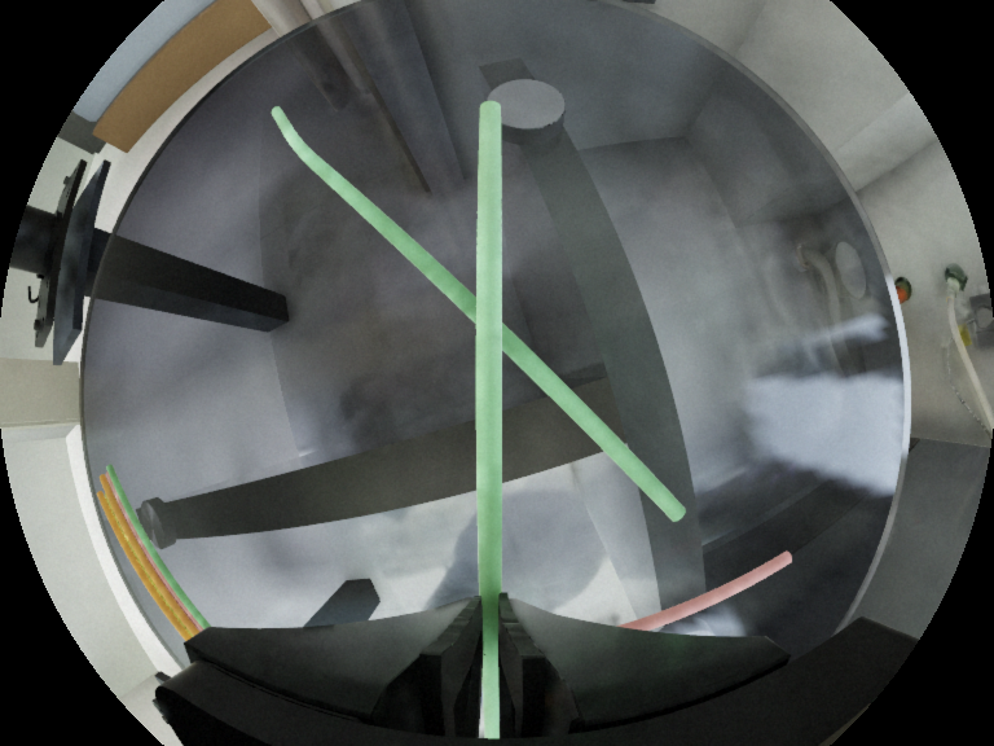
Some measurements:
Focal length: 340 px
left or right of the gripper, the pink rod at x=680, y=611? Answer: right
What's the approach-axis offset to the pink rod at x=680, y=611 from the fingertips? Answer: around 1.4 cm
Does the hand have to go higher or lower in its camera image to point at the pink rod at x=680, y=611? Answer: down
